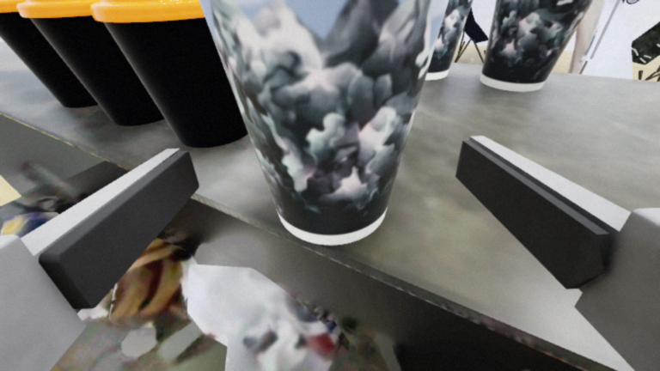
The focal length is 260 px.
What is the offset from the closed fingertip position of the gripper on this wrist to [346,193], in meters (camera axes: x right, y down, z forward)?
(0.008, 0.010, 0.019)

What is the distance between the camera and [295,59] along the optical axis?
6.7cm

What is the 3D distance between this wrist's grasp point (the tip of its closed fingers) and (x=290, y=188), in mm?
27

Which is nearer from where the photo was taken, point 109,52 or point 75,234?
point 75,234

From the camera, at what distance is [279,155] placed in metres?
0.093

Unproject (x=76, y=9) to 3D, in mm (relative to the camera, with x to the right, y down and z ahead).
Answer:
(-163, -113, 170)

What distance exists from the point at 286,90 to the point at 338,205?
1.95 inches

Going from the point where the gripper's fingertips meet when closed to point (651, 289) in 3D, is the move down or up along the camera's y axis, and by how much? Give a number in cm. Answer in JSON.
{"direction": "down", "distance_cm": 2.1}

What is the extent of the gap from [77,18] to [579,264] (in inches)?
10.82

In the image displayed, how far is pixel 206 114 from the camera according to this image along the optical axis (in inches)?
7.12

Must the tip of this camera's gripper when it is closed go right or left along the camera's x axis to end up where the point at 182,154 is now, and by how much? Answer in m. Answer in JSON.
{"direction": "left", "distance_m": 0.042}

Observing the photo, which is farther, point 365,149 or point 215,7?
point 365,149

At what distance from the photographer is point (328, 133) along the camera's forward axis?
8.2cm

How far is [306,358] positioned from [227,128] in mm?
281

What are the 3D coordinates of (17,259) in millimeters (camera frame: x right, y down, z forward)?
(-44, 11, 38)

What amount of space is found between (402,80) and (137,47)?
0.508ft

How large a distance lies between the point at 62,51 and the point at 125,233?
23.0 cm

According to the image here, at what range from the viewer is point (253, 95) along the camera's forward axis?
81 mm

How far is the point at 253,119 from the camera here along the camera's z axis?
0.294 ft

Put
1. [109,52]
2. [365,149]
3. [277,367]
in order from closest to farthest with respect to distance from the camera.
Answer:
1. [365,149]
2. [109,52]
3. [277,367]

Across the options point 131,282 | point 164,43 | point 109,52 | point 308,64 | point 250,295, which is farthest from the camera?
point 131,282

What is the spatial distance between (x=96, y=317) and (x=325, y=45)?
57.6cm

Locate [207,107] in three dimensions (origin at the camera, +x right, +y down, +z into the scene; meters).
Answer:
(-0.082, -0.052, 0.178)

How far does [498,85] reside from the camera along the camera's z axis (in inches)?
10.88

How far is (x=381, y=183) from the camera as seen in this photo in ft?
0.351

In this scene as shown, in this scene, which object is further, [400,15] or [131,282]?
[131,282]

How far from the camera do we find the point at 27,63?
0.787 feet
